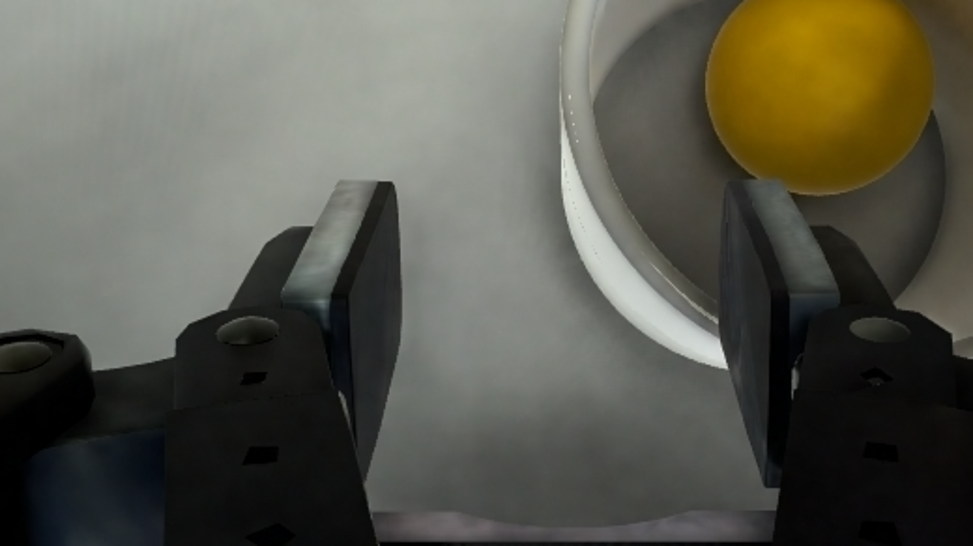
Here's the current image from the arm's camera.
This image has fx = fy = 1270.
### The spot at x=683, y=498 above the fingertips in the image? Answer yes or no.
No

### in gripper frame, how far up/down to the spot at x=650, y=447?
Down by 0.075 m

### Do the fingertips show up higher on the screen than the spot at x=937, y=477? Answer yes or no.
Yes

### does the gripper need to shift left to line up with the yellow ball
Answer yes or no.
No

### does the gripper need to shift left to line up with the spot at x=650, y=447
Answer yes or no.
No

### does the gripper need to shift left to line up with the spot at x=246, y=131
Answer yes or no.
Yes

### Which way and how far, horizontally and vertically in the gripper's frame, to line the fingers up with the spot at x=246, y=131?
Left by 0.065 m and down by 0.018 m

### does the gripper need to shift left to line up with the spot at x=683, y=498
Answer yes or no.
No

